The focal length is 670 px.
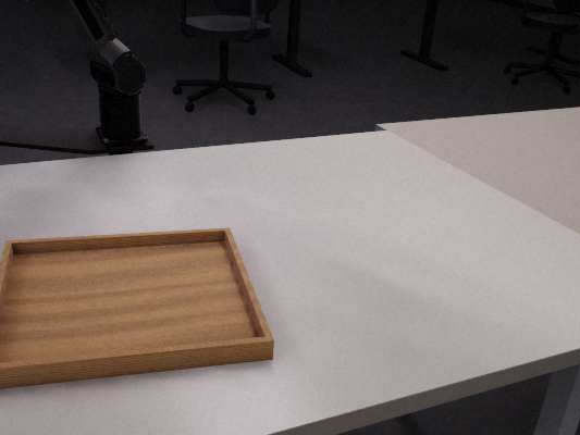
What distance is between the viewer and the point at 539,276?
0.907 m

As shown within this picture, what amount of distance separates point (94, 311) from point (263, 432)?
25.6cm

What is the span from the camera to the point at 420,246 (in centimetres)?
96.2

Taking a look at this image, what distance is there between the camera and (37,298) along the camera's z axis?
2.501 feet

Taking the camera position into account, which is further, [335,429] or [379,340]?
[379,340]

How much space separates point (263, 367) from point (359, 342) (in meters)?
0.118

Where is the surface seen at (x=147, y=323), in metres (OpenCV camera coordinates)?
(-0.158, 0.117, 0.734)

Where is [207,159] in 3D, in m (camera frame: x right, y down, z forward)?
(-0.151, -0.106, 1.211)

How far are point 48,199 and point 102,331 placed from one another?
37.5cm

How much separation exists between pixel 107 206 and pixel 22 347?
36.1 cm

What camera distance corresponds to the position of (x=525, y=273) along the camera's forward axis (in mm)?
912

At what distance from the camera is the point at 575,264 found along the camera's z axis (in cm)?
94.5

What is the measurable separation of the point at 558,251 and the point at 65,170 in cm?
79.5

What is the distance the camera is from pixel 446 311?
813 mm

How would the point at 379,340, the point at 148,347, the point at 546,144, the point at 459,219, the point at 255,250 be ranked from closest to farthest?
the point at 148,347, the point at 379,340, the point at 255,250, the point at 459,219, the point at 546,144

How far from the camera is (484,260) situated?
0.937 metres

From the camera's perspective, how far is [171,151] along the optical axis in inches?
48.56

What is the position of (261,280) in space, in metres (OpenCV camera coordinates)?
(-0.036, 0.080, 0.849)

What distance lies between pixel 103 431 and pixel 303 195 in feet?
1.906

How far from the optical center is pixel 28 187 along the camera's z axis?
1050mm

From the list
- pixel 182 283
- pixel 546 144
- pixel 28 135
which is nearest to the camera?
pixel 182 283

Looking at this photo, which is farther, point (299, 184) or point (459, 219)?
point (299, 184)

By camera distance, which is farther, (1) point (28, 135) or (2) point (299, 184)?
(1) point (28, 135)
